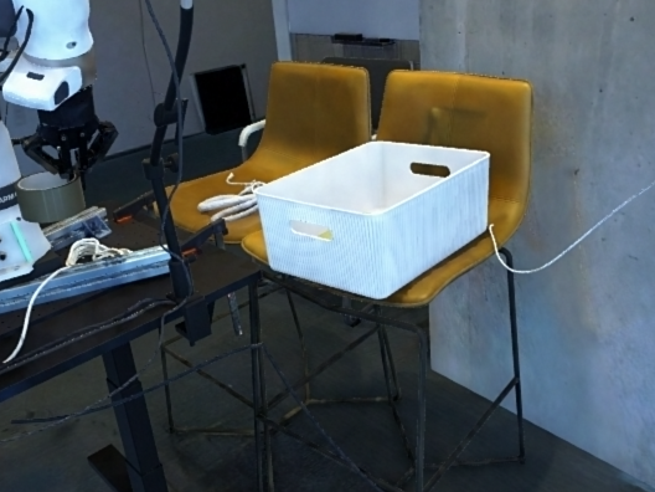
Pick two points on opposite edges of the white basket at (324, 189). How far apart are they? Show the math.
Physical size ~ 44.5 cm
Opposite edges: (260, 216), (487, 224)
Size in the image = sqrt((487 - 260)**2 + (224 - 216)**2) = 227 px
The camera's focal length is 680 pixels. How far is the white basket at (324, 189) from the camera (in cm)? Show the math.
Depth = focal length * physical size / size in the image = 680 * 44.5 / 227 = 133.3 cm
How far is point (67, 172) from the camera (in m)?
0.962
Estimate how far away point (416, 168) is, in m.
1.572
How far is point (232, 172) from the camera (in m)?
1.873
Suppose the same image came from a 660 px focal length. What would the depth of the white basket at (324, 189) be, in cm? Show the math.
Depth = focal length * physical size / size in the image = 660 * 44.5 / 227 = 129.4 cm
